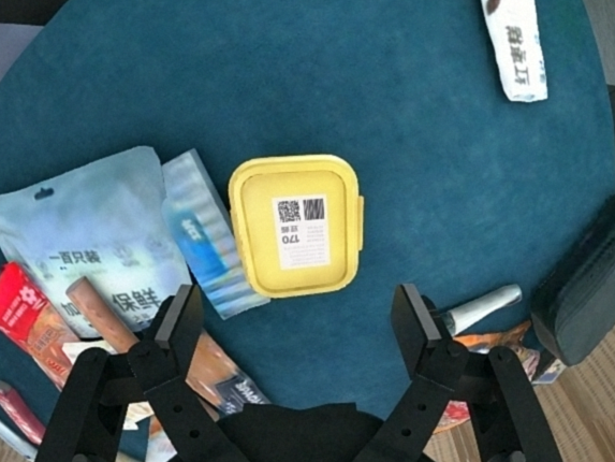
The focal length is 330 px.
**Which one's further back, the dark case at (574, 306) or the white patterned packet at (517, 16)?
A: the dark case
B: the white patterned packet**
A

**How far is the spot at pixel (239, 33) from where the picture was taken?
A: 45.6 cm
B: 29.7 cm
C: 69.9 cm
D: 19.4 cm**
D

**What is the true 3D distance from the dark case at (574, 306) to the spot at pixel (239, 45)?
A: 37.1 cm
B: 17.5 cm**
A

**The spot at pixel (239, 45) and the spot at pixel (79, 275): how much farther off is the second one?
A: 5.8 cm
B: 10.5 cm**
A

**So how far away from us is the spot at pixel (274, 204) in this picture?
A: 58.3 cm
B: 19.1 cm
C: 33.4 cm
D: 102.0 cm**
B

**How far does the camera sit from the spot at pixel (50, 13)?
A: 38.3 cm
B: 24.1 cm**
B

**How far does the camera sit from the spot at pixel (171, 25)?
A: 30.1 cm
B: 18.7 cm**
B

**What's the distance to the spot at pixel (592, 107) from the camera position?
A: 21.4 cm
B: 40.2 cm**
A

